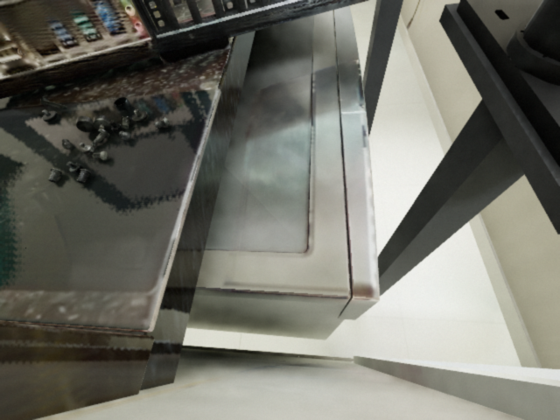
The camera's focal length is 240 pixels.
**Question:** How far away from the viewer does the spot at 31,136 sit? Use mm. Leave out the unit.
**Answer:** 199

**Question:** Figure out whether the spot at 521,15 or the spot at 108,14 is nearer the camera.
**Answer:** spot at 521,15

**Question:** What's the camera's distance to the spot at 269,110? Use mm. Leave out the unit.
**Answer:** 296

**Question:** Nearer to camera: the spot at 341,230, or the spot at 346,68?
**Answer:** spot at 341,230

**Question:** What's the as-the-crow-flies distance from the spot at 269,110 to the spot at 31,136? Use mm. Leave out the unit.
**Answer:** 224

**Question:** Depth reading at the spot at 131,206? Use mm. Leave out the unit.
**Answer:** 148

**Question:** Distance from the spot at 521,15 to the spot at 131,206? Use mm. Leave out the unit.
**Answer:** 292

